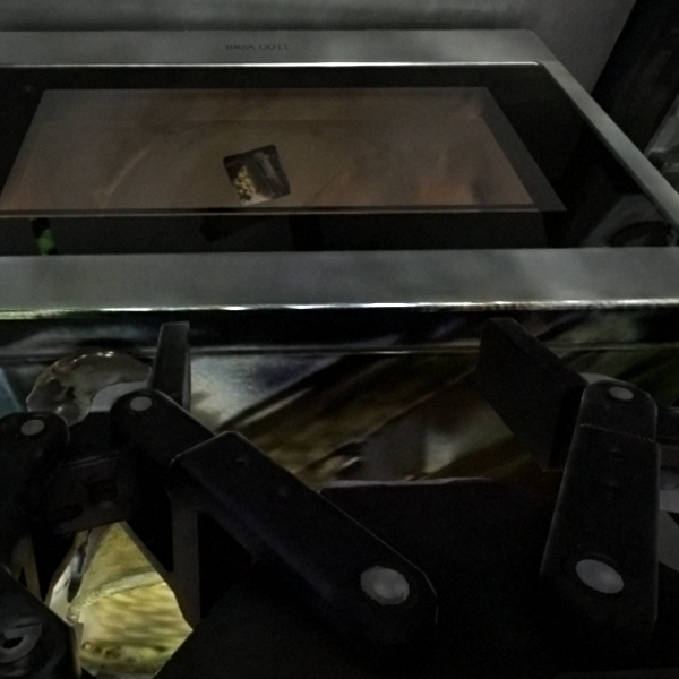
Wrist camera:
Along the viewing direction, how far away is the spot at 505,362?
It's 0.158 metres away.

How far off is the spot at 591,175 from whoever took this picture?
Close to 0.356 metres.

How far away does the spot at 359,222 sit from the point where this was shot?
I'd estimate 0.307 metres.

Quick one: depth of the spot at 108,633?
Depth: 0.455 metres.

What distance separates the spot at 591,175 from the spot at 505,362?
Roughly 0.242 metres in a straight line.

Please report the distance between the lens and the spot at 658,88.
0.500 metres.

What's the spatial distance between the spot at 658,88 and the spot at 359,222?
Roughly 0.337 metres.

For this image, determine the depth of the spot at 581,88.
Somewhere near 0.420 metres.

